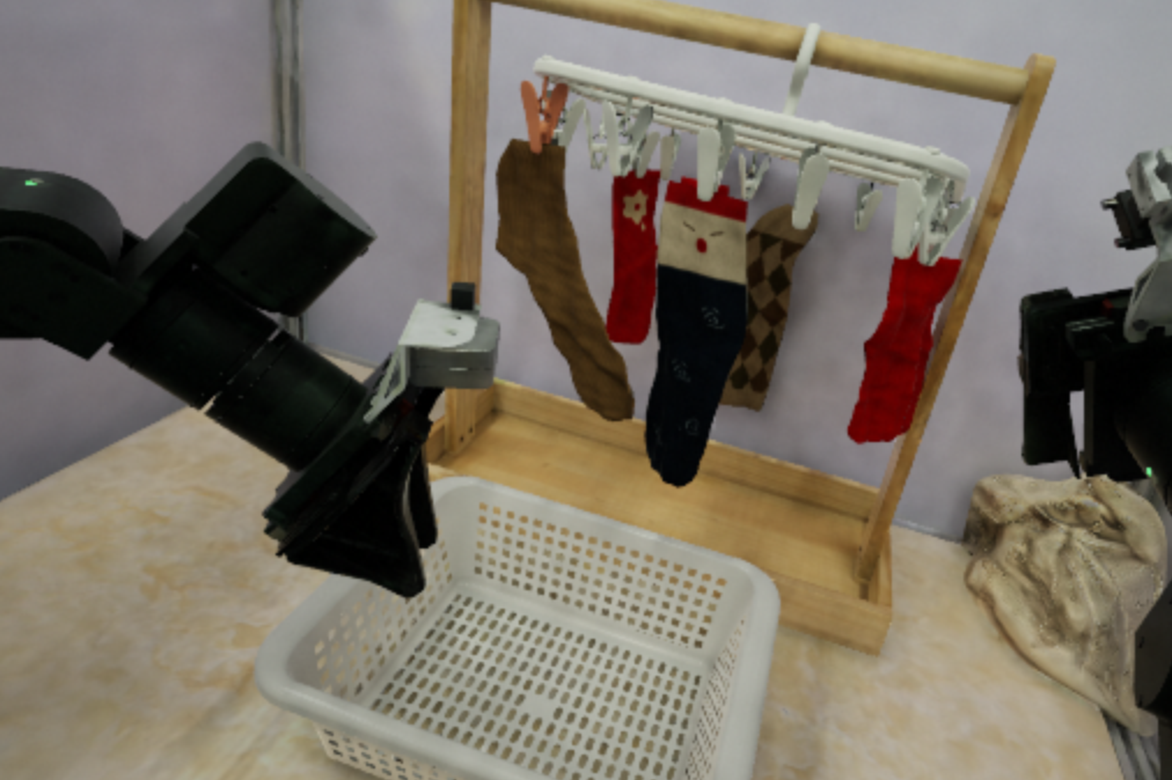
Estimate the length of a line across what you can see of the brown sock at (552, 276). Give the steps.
Actual span ~ 22.3 cm
Edge pixels: (513, 139), (589, 406)
Span in pixels = sqrt((589 - 513)**2 + (406 - 139)**2) = 278 px
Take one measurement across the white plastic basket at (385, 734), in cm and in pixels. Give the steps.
Actual span ~ 34.8 cm
Edge pixels: (305, 597), (756, 738)
Span in pixels = sqrt((756 - 305)**2 + (738 - 597)**2) = 473 px
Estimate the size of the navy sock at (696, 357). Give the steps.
Actual span ~ 21.8 cm
Edge pixels: (688, 483), (708, 201)
Span in pixels = sqrt((708 - 688)**2 + (483 - 201)**2) = 283 px
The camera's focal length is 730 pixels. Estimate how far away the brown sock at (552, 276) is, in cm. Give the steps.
Depth = focal length * actual span / span in pixels = 730 * 22.3 / 278 = 58.6 cm
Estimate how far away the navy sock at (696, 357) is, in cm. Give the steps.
Depth = focal length * actual span / span in pixels = 730 * 21.8 / 283 = 56.2 cm
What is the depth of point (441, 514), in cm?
68.7
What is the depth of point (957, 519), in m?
0.980
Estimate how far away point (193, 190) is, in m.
0.916
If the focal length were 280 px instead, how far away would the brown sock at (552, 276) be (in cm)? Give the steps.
Depth = focal length * actual span / span in pixels = 280 * 22.3 / 278 = 22.5 cm
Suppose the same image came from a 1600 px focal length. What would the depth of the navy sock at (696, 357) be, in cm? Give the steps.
Depth = focal length * actual span / span in pixels = 1600 * 21.8 / 283 = 123.3 cm
